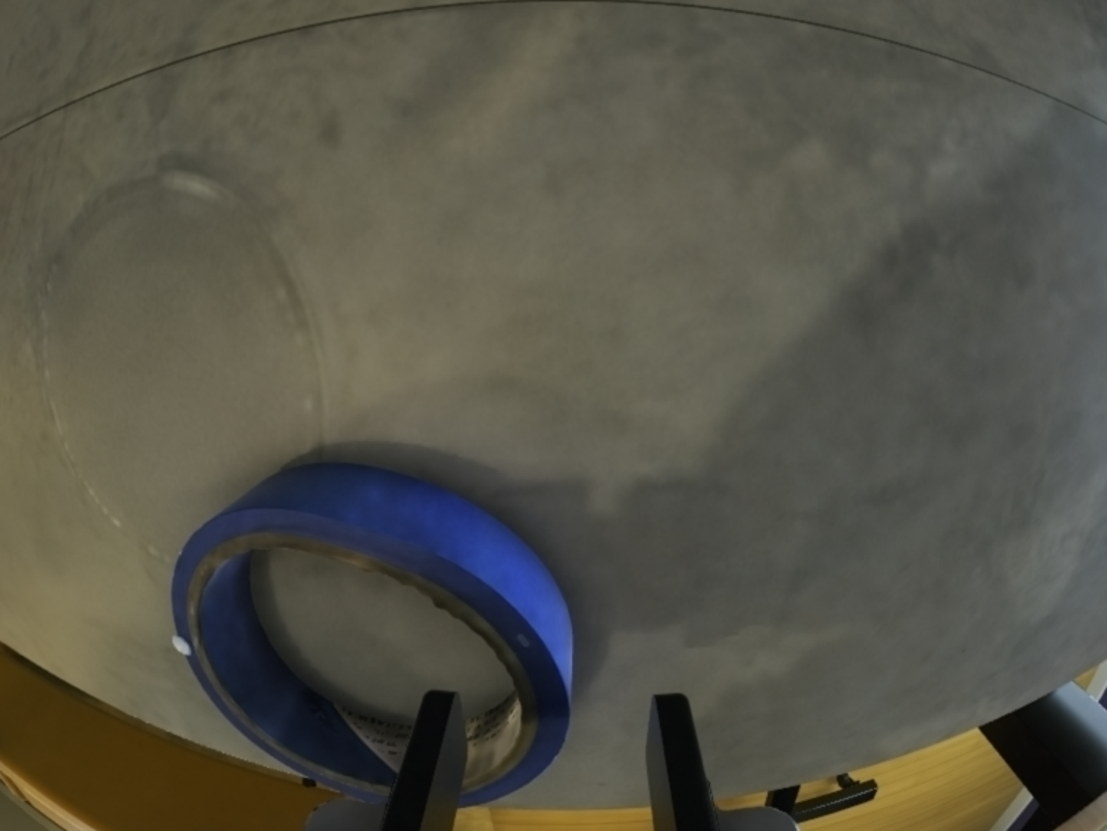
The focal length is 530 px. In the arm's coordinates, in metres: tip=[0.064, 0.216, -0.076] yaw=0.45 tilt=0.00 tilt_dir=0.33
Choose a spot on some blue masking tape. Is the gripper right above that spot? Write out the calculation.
Blue masking tape: pixel (207, 613)
Spot straight below the gripper: (554, 710)
Offset right in the picture ~ -0.080 m
Offset up in the picture ~ 0.012 m
Picture right, in the arm's axes = (cos(yaw), sin(yaw)) = (cos(0.45), sin(0.45)) = (0.900, 0.435)
Picture up, in the arm's axes = (-sin(yaw), cos(yaw)) = (-0.435, 0.900)
Move = offset right * picture right + offset up * picture up = -0.080 * (0.900, 0.435) + 0.012 * (-0.435, 0.900) = (-0.077, -0.024) m
Target = tip + move = (0.064, 0.216) + (-0.077, -0.024) = (-0.013, 0.192) m
Distance to move = sqrt((-0.077)**2 + (-0.024)**2) = 0.081 m
Lined up (within 0.02 m)? 0.081 >= 0.02, so no
